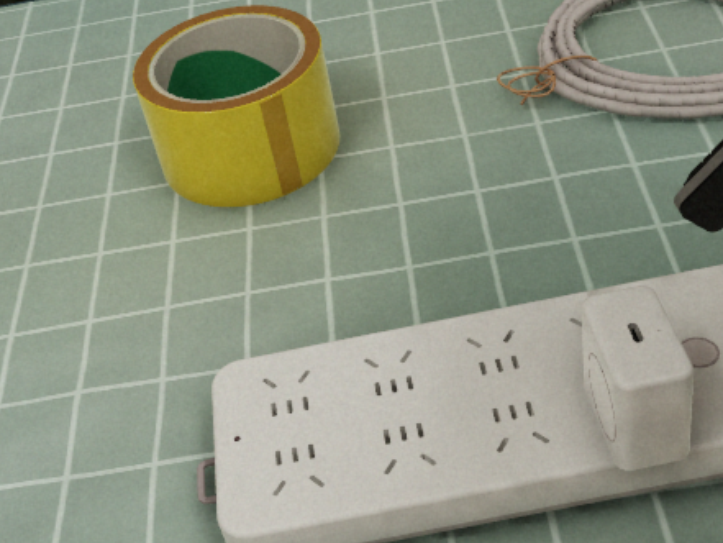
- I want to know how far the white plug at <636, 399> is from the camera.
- 15.3 inches.
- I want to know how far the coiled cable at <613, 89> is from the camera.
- 24.0 inches.
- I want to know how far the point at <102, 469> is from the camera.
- 19.3 inches.
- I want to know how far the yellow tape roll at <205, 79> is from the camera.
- 25.5 inches.
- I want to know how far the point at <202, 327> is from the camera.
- 21.4 inches.
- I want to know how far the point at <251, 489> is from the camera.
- 17.1 inches.
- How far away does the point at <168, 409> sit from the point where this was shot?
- 20.0 inches.
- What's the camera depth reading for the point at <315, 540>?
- 16.8 inches.
